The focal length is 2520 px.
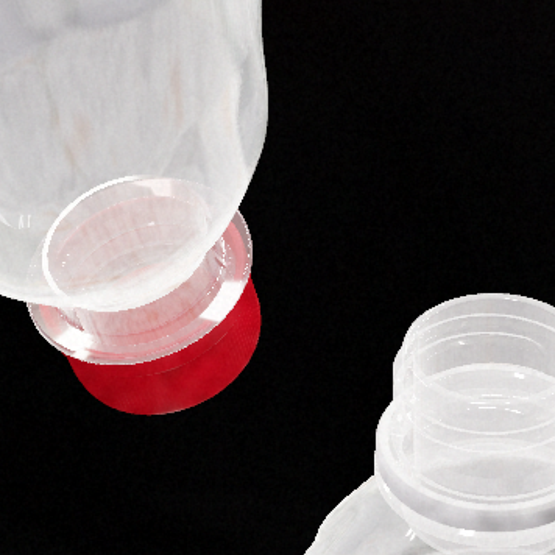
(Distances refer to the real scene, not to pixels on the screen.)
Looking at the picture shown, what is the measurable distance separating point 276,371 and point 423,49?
7.8 cm

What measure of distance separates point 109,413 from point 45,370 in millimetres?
16

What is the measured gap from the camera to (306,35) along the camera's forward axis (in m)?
0.422

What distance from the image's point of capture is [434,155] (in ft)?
1.387

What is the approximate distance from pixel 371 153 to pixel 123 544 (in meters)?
0.106

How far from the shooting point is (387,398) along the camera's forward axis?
17.98 inches

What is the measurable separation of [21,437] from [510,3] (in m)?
0.135

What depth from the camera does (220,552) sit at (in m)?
0.491

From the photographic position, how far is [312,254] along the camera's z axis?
1.464 feet

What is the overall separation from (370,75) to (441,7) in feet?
0.067

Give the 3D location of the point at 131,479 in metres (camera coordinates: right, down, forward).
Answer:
(-0.028, 0.039, 0.482)

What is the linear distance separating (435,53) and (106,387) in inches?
3.37

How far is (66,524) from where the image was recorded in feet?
1.598

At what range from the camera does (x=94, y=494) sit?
48.4cm

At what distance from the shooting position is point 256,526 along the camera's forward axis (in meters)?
0.485

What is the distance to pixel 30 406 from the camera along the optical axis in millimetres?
471

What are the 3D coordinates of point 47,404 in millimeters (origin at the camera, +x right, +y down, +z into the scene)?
(-43, 24, 471)

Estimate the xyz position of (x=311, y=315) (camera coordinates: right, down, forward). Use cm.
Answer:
(0.6, 0.7, 45.4)
